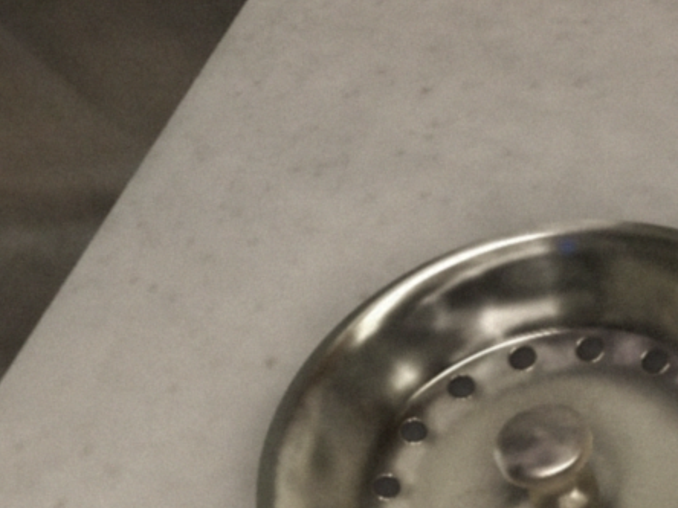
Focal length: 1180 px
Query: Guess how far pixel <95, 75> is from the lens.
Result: 48.0 centimetres
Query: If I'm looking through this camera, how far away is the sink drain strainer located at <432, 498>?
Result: 17.8 centimetres
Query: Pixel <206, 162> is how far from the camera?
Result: 28.5 centimetres
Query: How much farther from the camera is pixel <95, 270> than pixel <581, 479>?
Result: 10.0 centimetres
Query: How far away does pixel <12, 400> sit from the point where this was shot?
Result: 24.4 centimetres
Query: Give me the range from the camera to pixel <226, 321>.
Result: 23.9 centimetres
